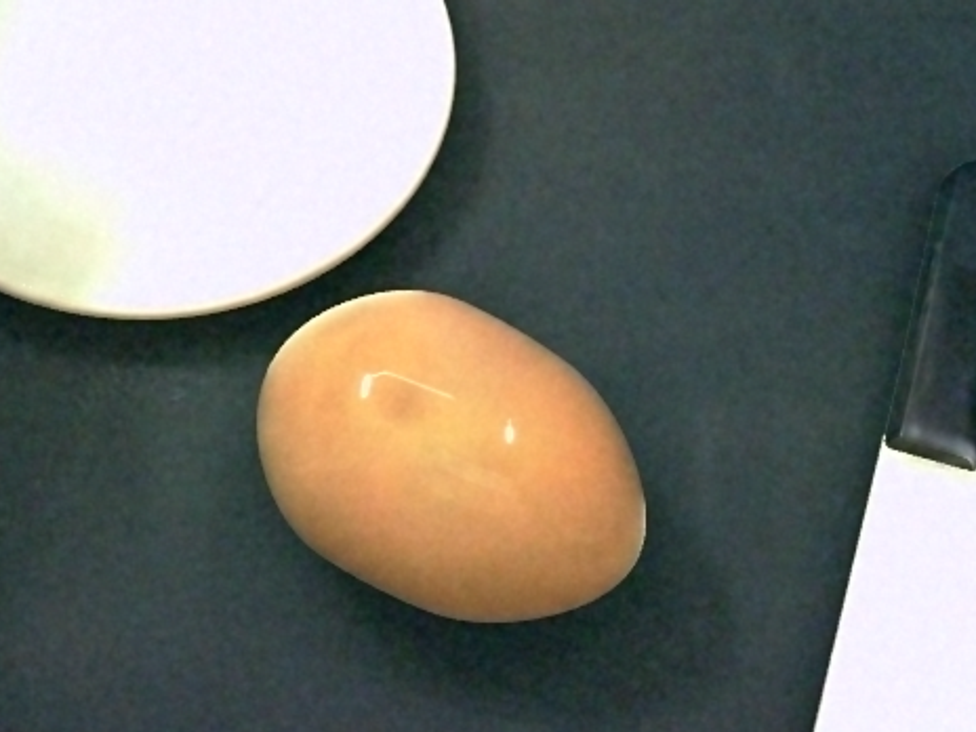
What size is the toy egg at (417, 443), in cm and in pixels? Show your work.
Real size ≈ 5.8 cm
Edge pixels: (267, 368), (639, 554)
Size in the image = √((639 − 267)² + (554 − 368)²) = 416 px
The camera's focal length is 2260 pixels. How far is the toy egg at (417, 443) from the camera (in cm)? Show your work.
Distance from the camera = focal length × real size ÷ size in the image = 2260 × 5.8 ÷ 416 = 31.5 cm
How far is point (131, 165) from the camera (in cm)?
36.6
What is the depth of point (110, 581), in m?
0.333
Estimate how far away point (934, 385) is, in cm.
34.9
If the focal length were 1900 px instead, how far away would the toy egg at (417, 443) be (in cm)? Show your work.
Distance from the camera = focal length × real size ÷ size in the image = 1900 × 5.8 ÷ 416 = 26.5 cm
